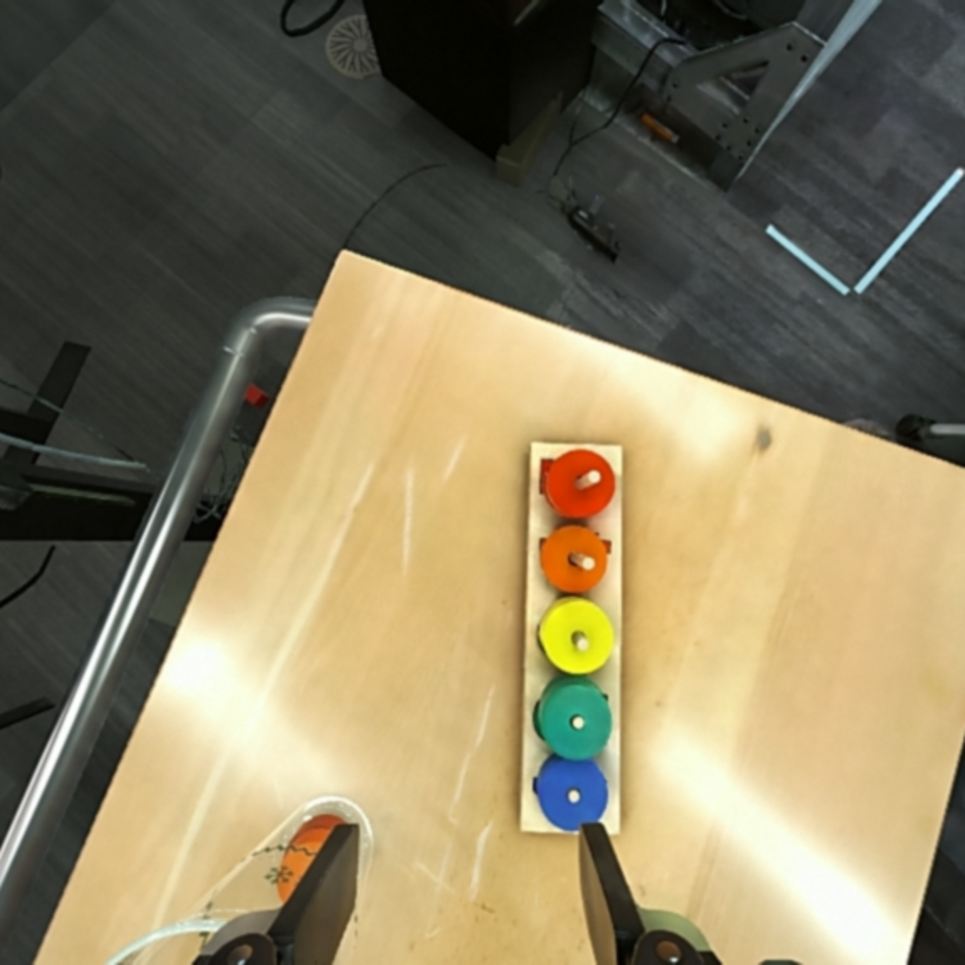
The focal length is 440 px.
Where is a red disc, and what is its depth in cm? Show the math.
Position in the image: (568, 503)
Edges: (580, 448), (580, 517)
Size in the image = 517 − 448 = 69 px
Actual size ≈ 3.7 cm
Depth = focal length × actual size / size in the image = 440 × 3.7 / 69 = 23.6 cm
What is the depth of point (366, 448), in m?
0.270
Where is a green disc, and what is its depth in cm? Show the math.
Position in the image: (580, 699)
Edges: (539, 719), (611, 719)
Size in the image = 611 − 539 = 72 px
Actual size ≈ 3.6 cm
Depth = focal length × actual size / size in the image = 440 × 3.6 / 72 = 22.0 cm
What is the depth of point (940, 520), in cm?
26.4
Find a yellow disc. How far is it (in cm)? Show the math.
Position in the image: (568, 659)
Edges: (577, 598), (577, 673)
Size in the image = 673 − 598 = 75 px
Actual size ≈ 3.8 cm
Depth = focal length × actual size / size in the image = 440 × 3.8 / 75 = 22.3 cm
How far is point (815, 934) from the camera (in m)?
0.242
